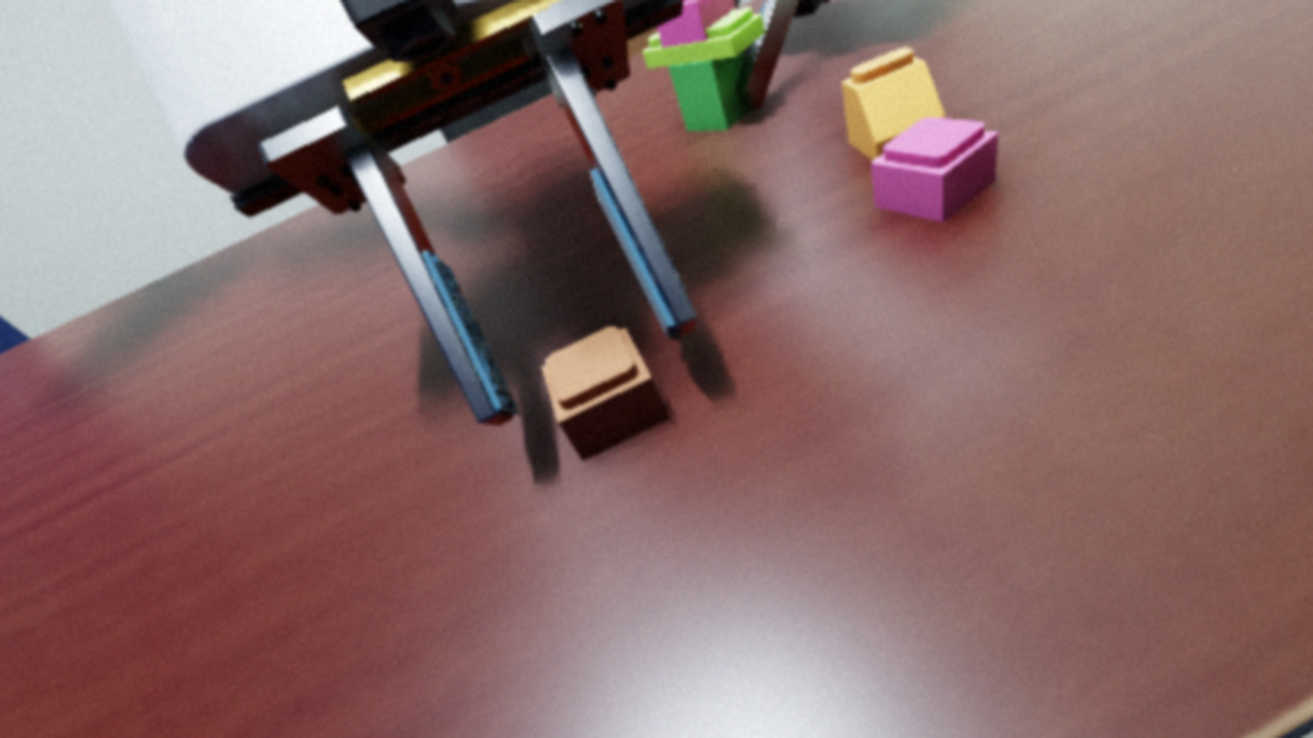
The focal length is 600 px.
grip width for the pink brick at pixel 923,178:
46mm
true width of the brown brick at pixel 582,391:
31mm
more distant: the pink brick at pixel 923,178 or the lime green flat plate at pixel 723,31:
The lime green flat plate
